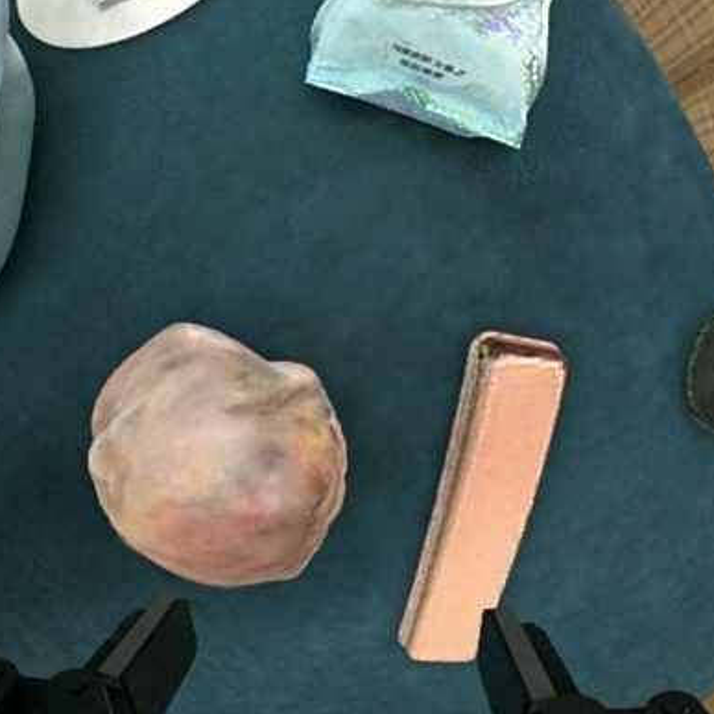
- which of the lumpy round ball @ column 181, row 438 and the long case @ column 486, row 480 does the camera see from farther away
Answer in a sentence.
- Of the lumpy round ball @ column 181, row 438 and the long case @ column 486, row 480, the more distant from the viewpoint is the long case.
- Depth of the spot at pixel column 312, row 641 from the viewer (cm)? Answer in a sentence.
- Seen from the camera, the spot at pixel column 312, row 641 lies at a depth of 25.3 cm.
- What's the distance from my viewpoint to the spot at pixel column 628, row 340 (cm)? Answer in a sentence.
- The depth of the spot at pixel column 628, row 340 is 22.9 cm.
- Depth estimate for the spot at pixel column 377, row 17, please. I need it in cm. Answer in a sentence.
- In this image, the depth of the spot at pixel column 377, row 17 is roughly 15.2 cm.
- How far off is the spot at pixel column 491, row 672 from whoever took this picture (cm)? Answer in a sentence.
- From the lens, the spot at pixel column 491, row 672 is about 8.7 cm away.
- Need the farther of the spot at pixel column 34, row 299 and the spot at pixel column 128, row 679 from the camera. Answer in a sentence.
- From the camera's viewpoint, the farther of the spot at pixel column 34, row 299 and the spot at pixel column 128, row 679 is the spot at pixel column 34, row 299.
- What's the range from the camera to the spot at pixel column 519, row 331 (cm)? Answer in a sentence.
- Along the camera's viewing axis, the spot at pixel column 519, row 331 is 22.8 cm out.
